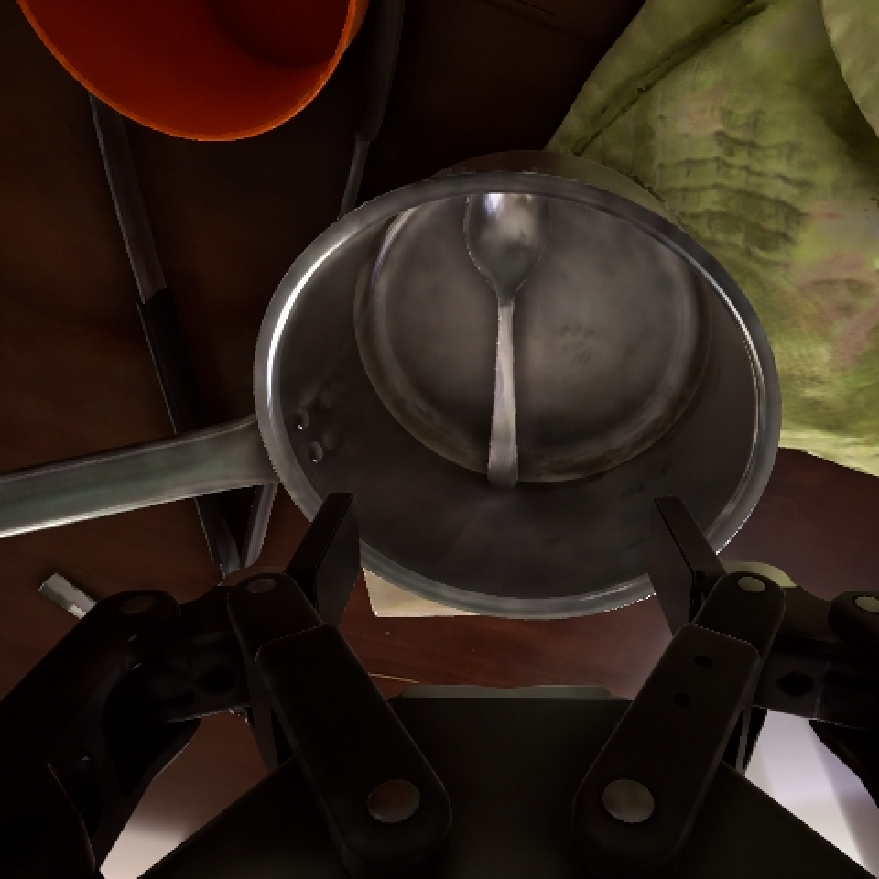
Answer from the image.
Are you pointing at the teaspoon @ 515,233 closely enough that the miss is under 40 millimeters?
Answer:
No.
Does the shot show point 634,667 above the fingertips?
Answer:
No.
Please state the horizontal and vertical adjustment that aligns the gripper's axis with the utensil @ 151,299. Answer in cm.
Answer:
Left 13.2 centimeters, up 3.6 centimeters.
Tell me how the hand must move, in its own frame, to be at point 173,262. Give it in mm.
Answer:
Left 128 millimeters, up 48 millimeters, forward 121 millimeters.
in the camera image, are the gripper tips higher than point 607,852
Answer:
Yes.
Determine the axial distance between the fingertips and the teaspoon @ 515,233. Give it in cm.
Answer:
10.0 centimeters.
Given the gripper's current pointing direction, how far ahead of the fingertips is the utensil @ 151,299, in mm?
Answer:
107 millimeters.
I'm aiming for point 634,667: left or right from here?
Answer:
Right.
